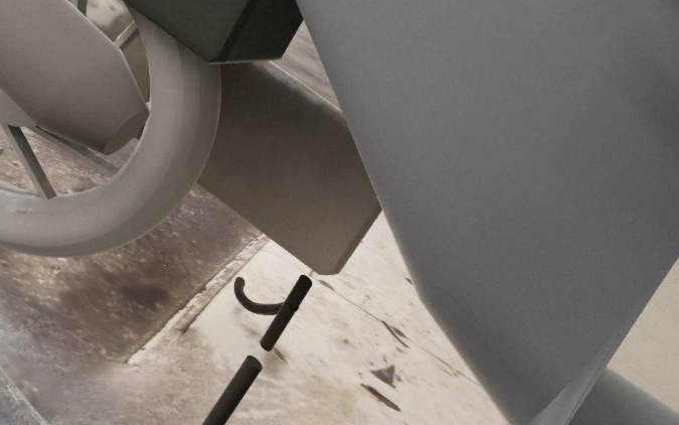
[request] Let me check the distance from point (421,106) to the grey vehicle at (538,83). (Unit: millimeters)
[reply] About 106 millimeters
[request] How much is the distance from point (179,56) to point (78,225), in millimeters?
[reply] About 252 millimeters
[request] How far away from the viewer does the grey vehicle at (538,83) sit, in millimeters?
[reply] About 709 millimeters
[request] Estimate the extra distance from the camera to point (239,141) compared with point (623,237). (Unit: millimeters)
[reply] About 318 millimeters
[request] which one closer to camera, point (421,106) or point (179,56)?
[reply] Point (421,106)
